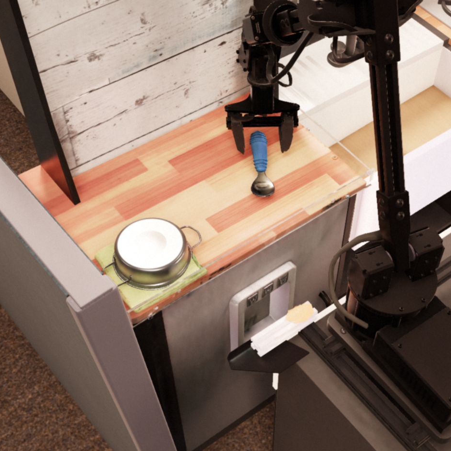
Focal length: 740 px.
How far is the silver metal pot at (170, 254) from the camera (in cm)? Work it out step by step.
True span: about 9.2 cm
Edge pixels: (116, 239), (185, 270)
Apparent span = sqrt((185 - 116)^2 + (270 - 239)^2) = 76 px
Distance from the camera = focal length * true span / apparent span = 740 * 9.2 / 76 = 89.6 cm
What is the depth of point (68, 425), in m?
1.372
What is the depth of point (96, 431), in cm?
136.9
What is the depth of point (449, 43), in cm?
124.4
